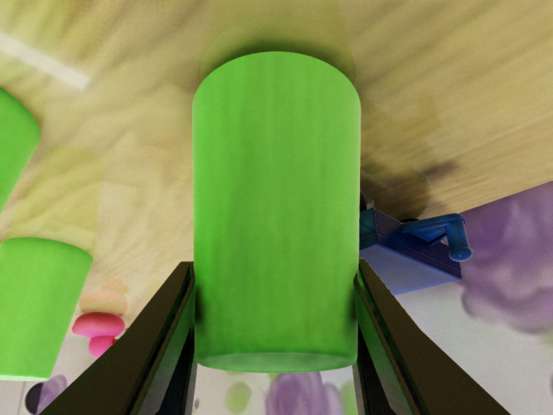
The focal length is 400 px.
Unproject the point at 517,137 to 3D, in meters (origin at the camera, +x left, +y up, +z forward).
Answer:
(-0.103, 0.030, 0.170)

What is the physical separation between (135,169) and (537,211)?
8.19 inches

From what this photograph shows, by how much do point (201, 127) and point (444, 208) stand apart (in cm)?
16.1

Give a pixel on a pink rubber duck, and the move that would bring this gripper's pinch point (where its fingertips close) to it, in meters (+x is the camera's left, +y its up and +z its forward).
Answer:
[100, 340], offset (0.196, -0.126, 0.320)

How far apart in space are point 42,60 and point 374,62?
0.11 meters

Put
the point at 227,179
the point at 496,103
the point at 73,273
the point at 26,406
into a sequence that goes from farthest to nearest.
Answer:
the point at 26,406, the point at 73,273, the point at 496,103, the point at 227,179

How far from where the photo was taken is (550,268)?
19.7 cm

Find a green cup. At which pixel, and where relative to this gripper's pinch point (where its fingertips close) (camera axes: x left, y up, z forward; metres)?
[267, 252], offset (0.002, 0.011, -0.026)

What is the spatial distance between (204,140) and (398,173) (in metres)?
0.11

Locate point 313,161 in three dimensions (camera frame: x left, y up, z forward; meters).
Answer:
(-0.010, 0.012, 0.107)

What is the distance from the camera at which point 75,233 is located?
0.851ft

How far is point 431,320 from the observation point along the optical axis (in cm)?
23.7

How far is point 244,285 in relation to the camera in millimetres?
93

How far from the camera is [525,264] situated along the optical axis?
0.21 meters

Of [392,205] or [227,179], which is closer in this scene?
[227,179]

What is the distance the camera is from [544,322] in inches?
7.61

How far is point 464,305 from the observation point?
22.4 centimetres

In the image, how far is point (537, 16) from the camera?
0.12m

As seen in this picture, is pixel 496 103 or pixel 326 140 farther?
pixel 496 103
